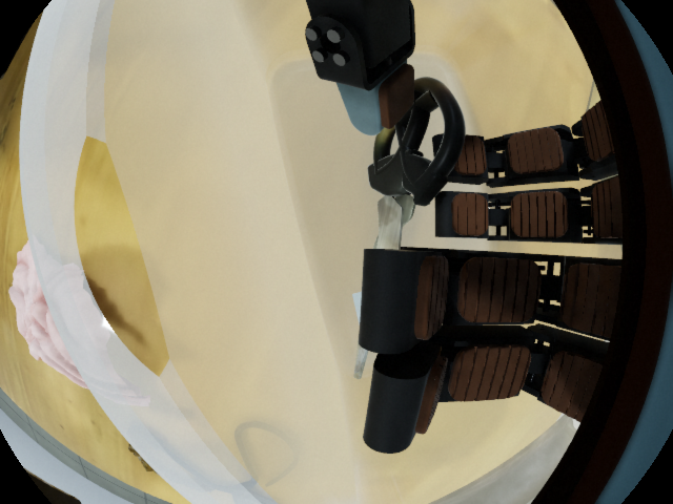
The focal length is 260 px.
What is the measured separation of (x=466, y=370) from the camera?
60 millimetres

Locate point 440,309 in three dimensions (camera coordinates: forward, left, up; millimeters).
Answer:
(54, -23, -13)

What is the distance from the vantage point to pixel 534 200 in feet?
0.262

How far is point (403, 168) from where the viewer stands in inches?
4.20

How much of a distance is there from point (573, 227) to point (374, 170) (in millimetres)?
94

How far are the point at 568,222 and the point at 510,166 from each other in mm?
34

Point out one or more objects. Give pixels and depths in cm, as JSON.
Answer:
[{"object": "black-handled scissors", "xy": [386, 181], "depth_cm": 11.7}]

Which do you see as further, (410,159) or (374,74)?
(410,159)

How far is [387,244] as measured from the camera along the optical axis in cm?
12.1

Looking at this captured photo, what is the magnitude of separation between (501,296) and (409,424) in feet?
0.132

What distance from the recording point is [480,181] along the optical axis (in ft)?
0.336

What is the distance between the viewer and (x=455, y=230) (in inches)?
3.90

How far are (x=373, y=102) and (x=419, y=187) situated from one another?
4.1 cm

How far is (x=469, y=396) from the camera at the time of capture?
60mm

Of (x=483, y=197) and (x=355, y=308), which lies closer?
(x=483, y=197)

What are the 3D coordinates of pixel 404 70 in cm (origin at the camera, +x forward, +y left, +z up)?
(6.5, -2.1, 5.5)

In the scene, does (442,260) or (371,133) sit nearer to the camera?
(442,260)

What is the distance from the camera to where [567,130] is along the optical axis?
0.067 m
